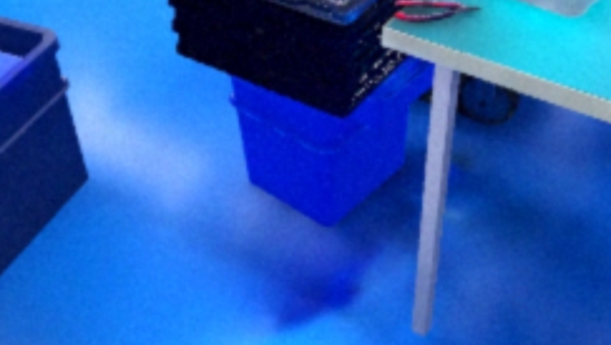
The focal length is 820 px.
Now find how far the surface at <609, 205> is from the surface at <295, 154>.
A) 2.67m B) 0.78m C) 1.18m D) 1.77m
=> B)
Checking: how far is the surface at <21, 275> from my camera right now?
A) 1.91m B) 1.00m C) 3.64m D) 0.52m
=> A)
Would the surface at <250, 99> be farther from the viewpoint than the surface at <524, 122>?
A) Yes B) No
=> B)
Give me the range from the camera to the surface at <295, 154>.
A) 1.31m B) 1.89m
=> B)
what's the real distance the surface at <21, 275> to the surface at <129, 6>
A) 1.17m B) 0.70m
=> A)
